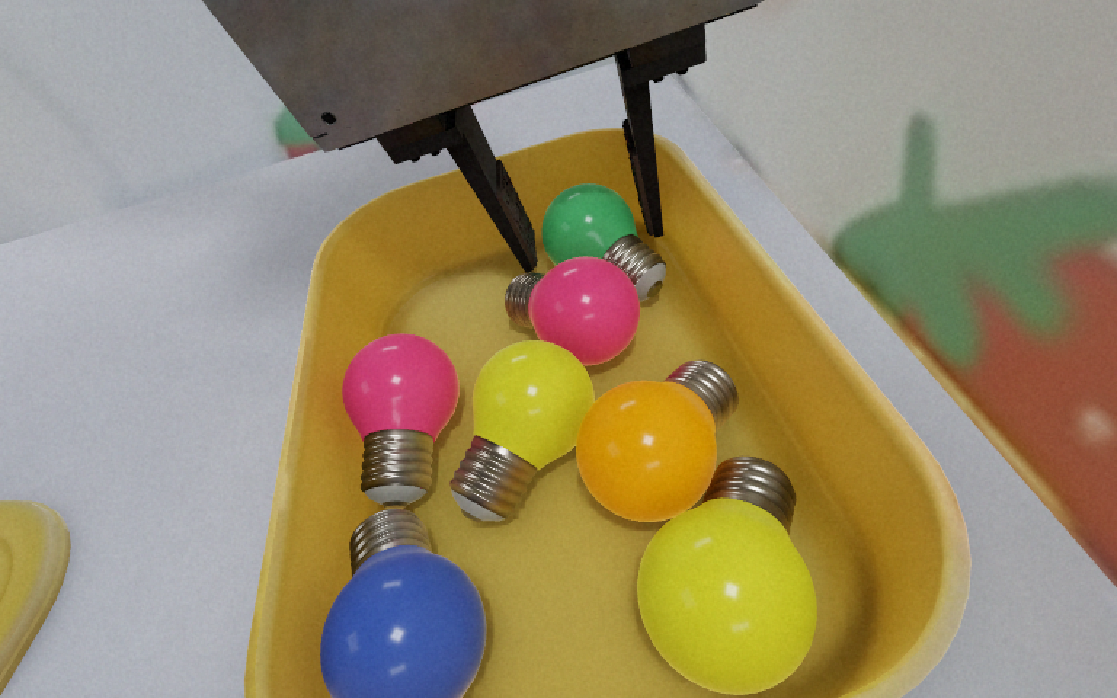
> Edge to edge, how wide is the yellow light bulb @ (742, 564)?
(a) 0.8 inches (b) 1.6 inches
b
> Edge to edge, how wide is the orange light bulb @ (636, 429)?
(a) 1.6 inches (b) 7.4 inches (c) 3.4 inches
a
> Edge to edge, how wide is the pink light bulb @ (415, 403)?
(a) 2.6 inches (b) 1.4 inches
b
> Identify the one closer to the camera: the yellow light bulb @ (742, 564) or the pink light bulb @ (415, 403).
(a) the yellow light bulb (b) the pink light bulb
a
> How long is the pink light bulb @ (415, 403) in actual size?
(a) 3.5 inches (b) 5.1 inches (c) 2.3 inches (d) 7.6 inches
c
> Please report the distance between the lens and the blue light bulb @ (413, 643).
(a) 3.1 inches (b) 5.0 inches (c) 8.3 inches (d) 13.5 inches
b
